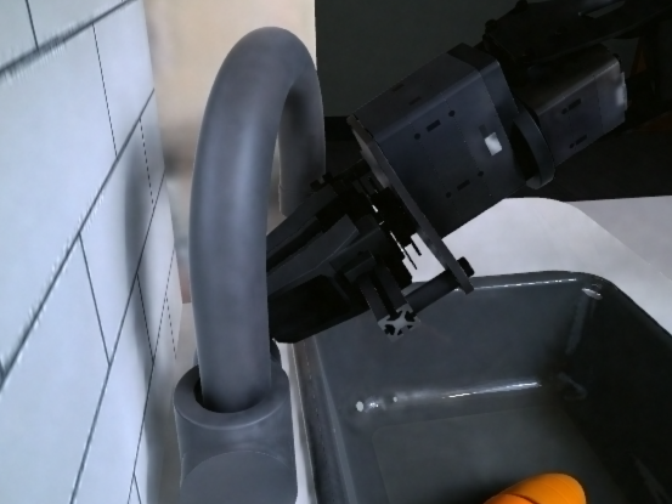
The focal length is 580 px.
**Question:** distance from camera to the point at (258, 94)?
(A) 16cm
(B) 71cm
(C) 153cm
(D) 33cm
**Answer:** (A)

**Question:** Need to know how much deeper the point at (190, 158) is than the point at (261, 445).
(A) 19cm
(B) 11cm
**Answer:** (B)

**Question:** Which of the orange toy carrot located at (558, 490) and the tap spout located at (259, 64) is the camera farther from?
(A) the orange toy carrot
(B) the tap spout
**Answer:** (A)

